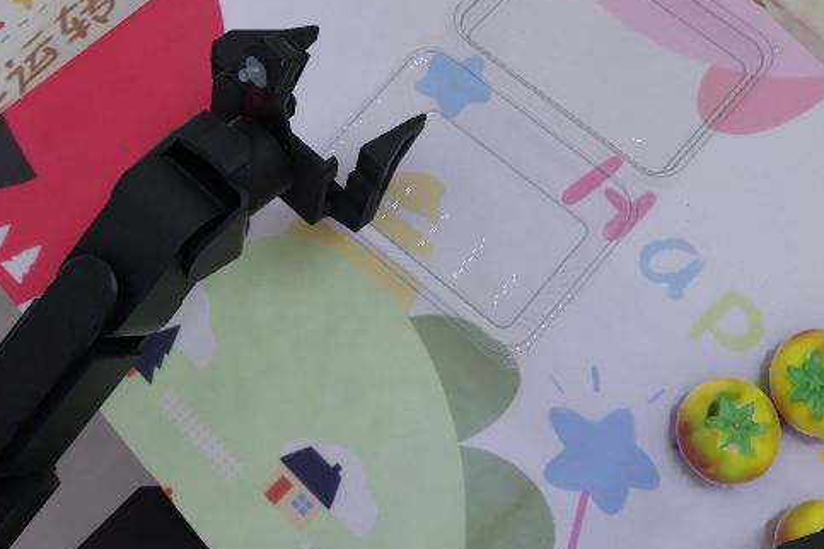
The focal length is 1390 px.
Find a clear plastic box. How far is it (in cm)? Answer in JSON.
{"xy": [447, 225], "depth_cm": 107.5}
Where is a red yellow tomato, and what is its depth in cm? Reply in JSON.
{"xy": [727, 437], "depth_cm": 94.7}
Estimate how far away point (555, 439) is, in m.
1.010
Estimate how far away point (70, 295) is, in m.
0.834
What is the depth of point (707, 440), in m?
0.951
